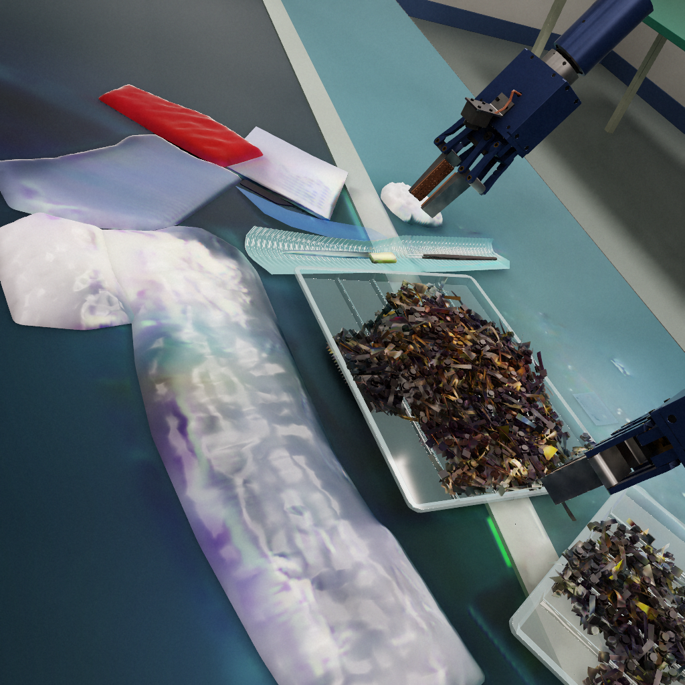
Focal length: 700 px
the red cloth seen at (x=187, y=136) or the clear plastic bag seen at (x=231, y=488) nearer to camera
The closer one is the clear plastic bag.
Depth-wise, pixel (x=248, y=483) or pixel (x=149, y=97): which comes first?
Pixel (x=248, y=483), I think.
What's the distance from my viewpoint to pixel (x=386, y=543)? Round it.
It's 54 centimeters away.
How far off is pixel (x=613, y=457) from whoever took this picture? Round it.
About 47 centimeters.
How long would a straight line from the red cloth seen at (x=187, y=136) to pixel (x=386, y=543) be? Round it.
Looks like 62 centimeters.
From the camera's point of view, which is nearer: pixel (x=187, y=515) or pixel (x=631, y=10)?
Pixel (x=187, y=515) is closest.
Is pixel (x=353, y=492) less than 30 centimeters out from the lens? Return a boolean.
False
Tell me how far it is between pixel (x=631, y=10) and the clear plastic bag seen at (x=231, y=488). Round it.
approx 60 centimeters
